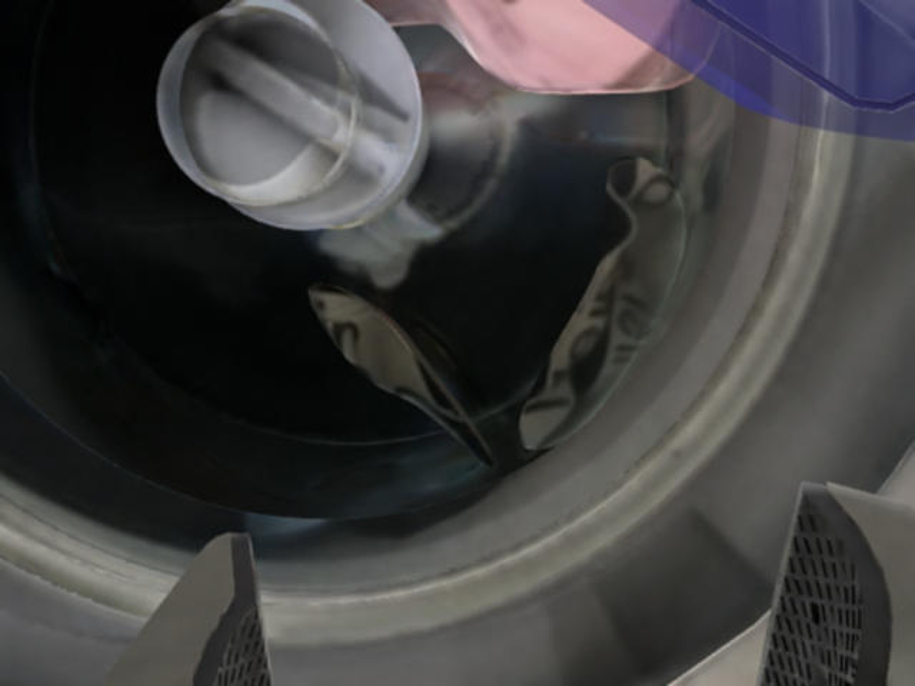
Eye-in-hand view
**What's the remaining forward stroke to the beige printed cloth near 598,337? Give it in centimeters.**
Approximately 29.9 centimeters.

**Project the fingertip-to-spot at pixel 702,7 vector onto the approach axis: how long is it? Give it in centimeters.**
That'd be 10.6 centimeters.

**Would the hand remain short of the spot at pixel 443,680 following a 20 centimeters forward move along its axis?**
No

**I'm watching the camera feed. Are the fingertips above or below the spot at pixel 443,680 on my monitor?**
The fingertips appear above the spot at pixel 443,680 in the picture.

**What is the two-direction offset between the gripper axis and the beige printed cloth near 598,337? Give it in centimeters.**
Move 4.6 centimeters right and 14.3 centimeters down.

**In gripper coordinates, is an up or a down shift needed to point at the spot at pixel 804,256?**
You'd move down.

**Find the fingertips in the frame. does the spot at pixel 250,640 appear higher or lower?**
The spot at pixel 250,640 is lower in the frame.

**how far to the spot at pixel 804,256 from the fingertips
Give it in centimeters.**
Looks like 23.0 centimeters.

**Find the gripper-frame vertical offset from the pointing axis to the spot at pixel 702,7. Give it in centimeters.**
You need 5.3 centimeters up.

